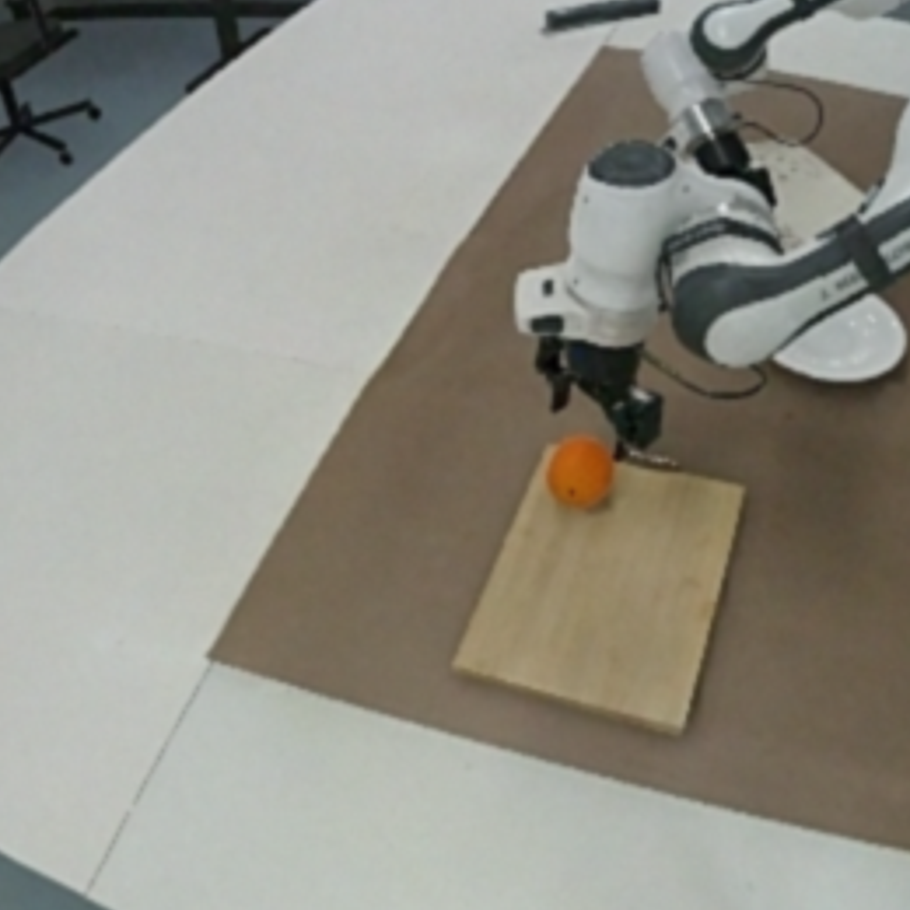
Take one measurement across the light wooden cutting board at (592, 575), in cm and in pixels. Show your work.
Real size ≈ 23.7 cm
Edge pixels: (502, 549), (713, 610)
Size in the image = √((713 - 502)² + (610 - 549)²) = 220 px
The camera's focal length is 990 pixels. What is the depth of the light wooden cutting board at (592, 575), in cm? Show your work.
Distance = focal length × real size / size in the image = 990 × 23.7 / 220 = 106.7 cm
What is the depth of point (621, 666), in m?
0.985
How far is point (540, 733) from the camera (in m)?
0.956
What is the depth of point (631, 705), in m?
0.957
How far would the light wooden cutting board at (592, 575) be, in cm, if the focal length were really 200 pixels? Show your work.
Distance = focal length × real size / size in the image = 200 × 23.7 / 220 = 21.5 cm
